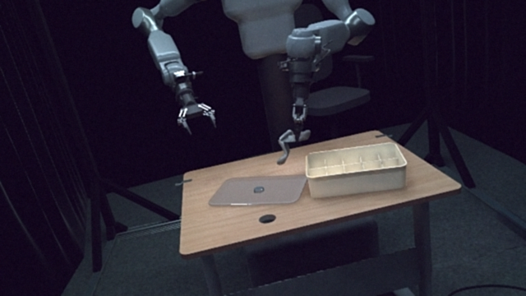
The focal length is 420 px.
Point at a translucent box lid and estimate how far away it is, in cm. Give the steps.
Location: (255, 185)
Endpoints: (215, 192), (303, 188)
Apparent size = √((303 − 215)² + (192 − 188)²) = 88 px
Physical size ≈ 29.5 cm
Distance = focal length × physical size / apparent size = 420 × 29.5 / 88 = 140.8 cm
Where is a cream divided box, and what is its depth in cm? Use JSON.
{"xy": [333, 164], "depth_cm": 140.1}
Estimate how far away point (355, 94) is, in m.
2.927
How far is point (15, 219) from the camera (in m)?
1.964
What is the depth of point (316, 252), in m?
1.721
